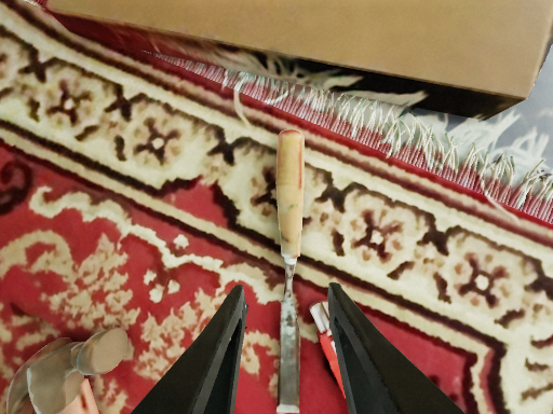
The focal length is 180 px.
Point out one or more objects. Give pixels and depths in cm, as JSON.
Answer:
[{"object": "wood handled chisel", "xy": [293, 207], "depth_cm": 16.1}]

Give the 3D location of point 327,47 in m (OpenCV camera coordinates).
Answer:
(0.046, -0.144, 0.166)

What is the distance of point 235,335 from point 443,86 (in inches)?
9.71

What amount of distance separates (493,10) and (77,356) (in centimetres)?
47.7

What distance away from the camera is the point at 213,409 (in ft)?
0.22

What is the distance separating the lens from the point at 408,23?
16.7 centimetres

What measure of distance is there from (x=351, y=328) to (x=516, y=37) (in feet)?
0.94

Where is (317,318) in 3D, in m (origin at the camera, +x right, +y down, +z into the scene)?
(0.037, 0.103, 0.169)

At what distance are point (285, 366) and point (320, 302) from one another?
6.5 centimetres

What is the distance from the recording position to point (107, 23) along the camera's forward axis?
178 mm

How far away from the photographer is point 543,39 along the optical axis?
0.16 meters

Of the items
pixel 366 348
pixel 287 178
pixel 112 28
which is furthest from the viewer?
pixel 112 28

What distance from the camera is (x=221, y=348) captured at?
6.1 centimetres

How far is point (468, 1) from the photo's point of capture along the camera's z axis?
0.17 meters

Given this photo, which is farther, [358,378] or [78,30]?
[78,30]

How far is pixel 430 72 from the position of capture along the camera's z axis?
6.36 inches

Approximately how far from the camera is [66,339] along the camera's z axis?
6.75 inches
